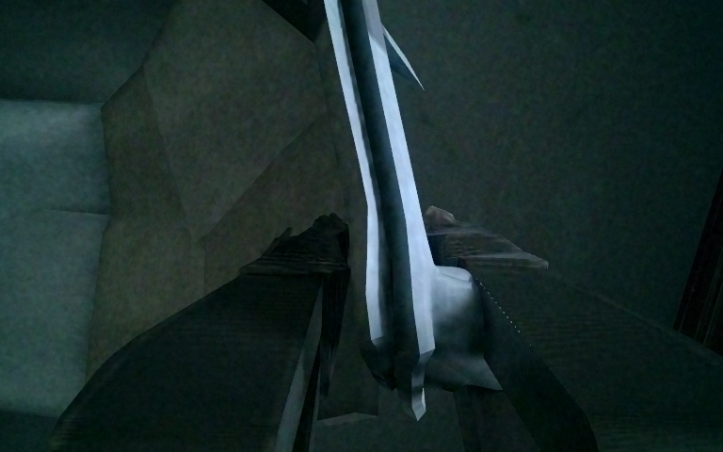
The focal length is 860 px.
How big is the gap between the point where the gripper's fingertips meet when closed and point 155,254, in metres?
0.154

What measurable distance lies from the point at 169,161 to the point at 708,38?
1.474 feet

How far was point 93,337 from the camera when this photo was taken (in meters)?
0.314

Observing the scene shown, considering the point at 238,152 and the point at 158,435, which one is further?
the point at 238,152

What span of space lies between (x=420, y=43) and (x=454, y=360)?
365mm

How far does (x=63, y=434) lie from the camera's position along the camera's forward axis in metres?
0.073

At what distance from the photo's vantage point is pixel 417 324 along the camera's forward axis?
0.294ft

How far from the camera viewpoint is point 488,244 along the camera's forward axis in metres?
0.126

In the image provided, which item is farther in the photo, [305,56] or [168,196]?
[168,196]

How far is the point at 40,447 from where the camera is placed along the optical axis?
0.377 m

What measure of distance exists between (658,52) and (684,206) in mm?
111

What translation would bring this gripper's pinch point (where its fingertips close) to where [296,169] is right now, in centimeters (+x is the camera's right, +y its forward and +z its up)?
(-2.0, 6.8, 1.4)

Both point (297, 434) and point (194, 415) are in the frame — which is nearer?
point (194, 415)

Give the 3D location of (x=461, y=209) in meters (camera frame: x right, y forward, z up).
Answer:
(0.057, 0.489, 0.009)

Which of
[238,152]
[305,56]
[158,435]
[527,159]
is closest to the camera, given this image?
[158,435]

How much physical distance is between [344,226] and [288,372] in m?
0.057

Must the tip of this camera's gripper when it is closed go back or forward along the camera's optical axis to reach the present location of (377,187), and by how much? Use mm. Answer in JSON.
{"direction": "back", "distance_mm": 50}

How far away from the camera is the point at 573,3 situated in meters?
0.514

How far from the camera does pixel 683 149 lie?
0.589 meters

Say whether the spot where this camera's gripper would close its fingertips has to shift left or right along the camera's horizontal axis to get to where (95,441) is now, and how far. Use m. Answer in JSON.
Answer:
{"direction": "left", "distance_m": 0.026}

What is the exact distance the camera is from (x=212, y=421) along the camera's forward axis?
0.246 feet

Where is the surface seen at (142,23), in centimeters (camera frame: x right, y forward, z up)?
(-9.5, 37.5, 8.8)

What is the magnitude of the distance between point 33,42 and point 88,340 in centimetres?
12.6

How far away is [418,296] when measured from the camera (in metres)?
0.092

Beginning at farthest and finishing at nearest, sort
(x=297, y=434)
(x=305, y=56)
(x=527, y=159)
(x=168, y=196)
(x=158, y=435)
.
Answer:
(x=527, y=159) → (x=168, y=196) → (x=305, y=56) → (x=297, y=434) → (x=158, y=435)

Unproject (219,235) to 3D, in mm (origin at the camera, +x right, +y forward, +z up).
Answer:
(-41, 249, -3)

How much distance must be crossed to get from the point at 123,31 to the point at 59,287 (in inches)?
4.64
